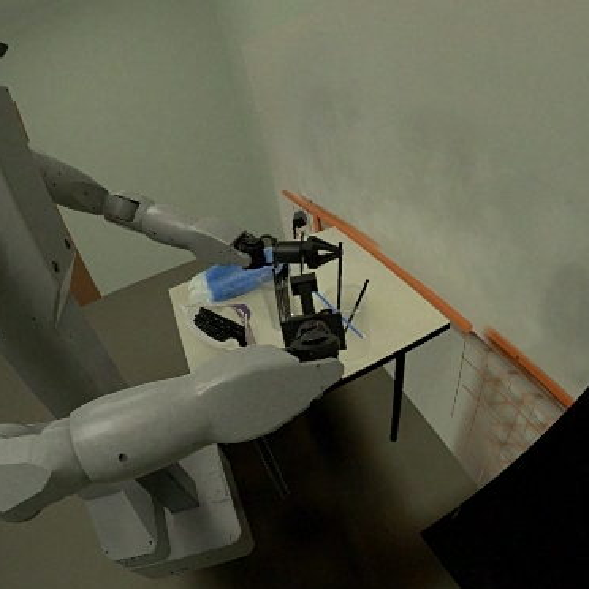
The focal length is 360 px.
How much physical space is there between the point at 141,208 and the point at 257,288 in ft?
1.809

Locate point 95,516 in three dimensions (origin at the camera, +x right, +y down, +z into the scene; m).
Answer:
(-0.677, 0.760, 0.915)

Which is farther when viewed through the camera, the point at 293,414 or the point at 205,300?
the point at 205,300

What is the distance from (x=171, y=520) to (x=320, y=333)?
111.1 cm

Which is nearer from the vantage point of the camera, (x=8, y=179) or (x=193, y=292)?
(x=8, y=179)

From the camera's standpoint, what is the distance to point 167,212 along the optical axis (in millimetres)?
876

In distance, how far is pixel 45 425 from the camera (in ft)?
1.144

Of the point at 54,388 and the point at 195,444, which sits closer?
the point at 195,444

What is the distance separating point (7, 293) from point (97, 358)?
0.301 metres

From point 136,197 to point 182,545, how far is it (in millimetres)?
1173

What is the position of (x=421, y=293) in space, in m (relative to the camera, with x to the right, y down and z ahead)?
(0.431, -0.006, 1.153)

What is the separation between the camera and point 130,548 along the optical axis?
884 mm

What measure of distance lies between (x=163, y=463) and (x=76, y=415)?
0.113 metres

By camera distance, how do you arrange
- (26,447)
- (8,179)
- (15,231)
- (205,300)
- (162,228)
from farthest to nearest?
(205,300) → (162,228) → (15,231) → (8,179) → (26,447)

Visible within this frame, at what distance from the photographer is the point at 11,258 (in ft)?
1.609

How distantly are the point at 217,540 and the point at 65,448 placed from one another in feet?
3.227

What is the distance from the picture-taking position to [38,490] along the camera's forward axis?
26.4cm

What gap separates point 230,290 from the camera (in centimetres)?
131.4

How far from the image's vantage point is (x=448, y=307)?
1.046 metres

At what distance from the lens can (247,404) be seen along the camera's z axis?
381mm

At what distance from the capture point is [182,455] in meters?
0.357

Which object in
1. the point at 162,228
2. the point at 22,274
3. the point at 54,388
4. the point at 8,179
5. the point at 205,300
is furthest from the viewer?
the point at 205,300

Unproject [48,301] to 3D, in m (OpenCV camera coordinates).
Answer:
(-0.461, 0.007, 0.557)
